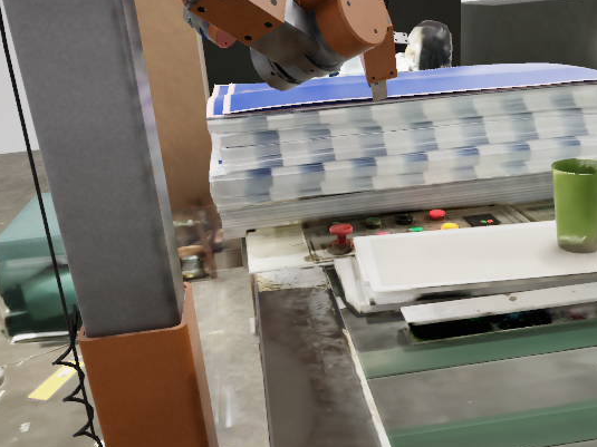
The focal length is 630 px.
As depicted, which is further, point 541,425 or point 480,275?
point 480,275

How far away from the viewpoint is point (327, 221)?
1111mm

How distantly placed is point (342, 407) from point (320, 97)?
0.57 m

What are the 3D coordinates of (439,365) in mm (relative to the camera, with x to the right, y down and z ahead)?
(158, 159, 703)

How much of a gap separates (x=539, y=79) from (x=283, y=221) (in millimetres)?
495

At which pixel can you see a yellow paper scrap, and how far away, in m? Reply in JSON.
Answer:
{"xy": [55, 381], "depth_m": 2.321}

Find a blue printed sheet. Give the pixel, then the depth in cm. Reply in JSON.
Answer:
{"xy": [473, 80], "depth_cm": 109.1}

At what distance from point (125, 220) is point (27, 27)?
0.23 meters

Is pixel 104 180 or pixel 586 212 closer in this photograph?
pixel 104 180

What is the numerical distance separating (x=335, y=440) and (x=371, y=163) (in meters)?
0.55

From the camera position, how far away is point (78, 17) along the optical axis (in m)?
0.67

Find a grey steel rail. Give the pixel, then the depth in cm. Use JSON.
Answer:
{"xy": [324, 415], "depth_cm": 62.7}

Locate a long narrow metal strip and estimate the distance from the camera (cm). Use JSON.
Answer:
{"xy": [453, 316], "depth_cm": 74.4}

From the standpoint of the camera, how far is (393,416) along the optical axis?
0.63 m

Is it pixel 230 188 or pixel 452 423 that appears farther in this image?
pixel 230 188

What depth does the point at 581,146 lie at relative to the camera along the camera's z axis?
3.464ft

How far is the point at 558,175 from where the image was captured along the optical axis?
2.749 ft

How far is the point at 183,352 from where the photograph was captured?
815mm

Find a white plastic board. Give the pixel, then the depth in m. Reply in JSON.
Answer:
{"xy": [484, 259], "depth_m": 0.872}

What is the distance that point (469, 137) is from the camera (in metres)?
1.06

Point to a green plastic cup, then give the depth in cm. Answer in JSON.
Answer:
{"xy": [589, 212], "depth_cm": 83.3}

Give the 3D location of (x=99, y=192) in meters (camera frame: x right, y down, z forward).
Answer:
(-0.232, -0.036, 0.736)

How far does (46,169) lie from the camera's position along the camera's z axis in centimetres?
72.5
